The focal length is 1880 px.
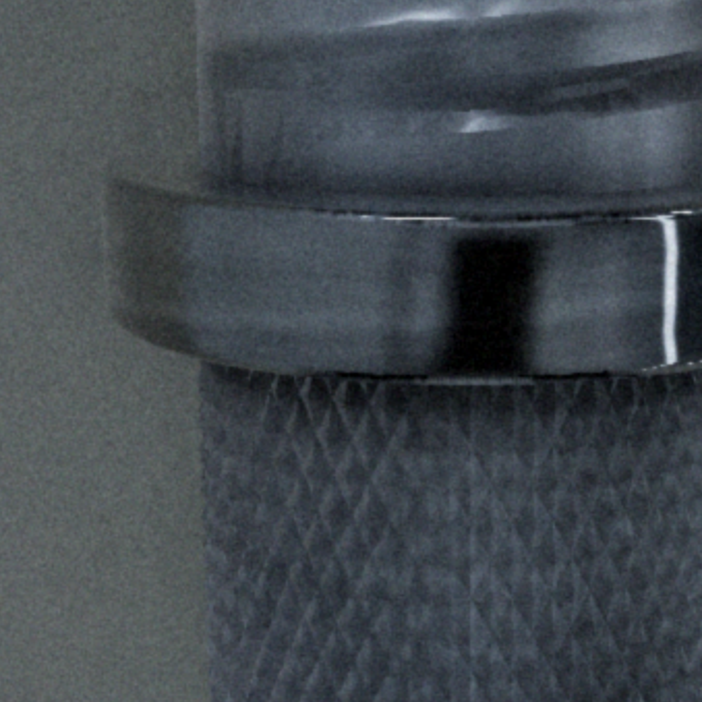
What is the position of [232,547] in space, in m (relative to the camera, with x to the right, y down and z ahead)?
(-0.005, 0.009, 0.082)

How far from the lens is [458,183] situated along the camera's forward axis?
73 mm

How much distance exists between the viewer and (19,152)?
0.537 feet

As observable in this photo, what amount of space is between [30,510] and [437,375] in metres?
0.104

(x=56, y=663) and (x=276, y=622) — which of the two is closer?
(x=276, y=622)

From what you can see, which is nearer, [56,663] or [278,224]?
[278,224]

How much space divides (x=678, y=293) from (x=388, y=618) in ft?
0.060

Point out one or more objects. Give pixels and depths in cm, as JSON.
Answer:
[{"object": "silver dumbbell bar", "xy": [431, 611], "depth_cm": 7.7}]

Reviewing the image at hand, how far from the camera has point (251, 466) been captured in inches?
3.16

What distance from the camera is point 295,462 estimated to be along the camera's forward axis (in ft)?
0.256

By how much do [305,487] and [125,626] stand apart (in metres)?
0.095

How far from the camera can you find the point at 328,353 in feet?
0.232

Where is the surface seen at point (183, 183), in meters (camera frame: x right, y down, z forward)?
(-0.007, -0.007, 0.077)

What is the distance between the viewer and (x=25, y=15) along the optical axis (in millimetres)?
162

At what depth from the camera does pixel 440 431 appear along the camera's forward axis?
75 millimetres

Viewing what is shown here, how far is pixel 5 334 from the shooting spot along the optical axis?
166 millimetres
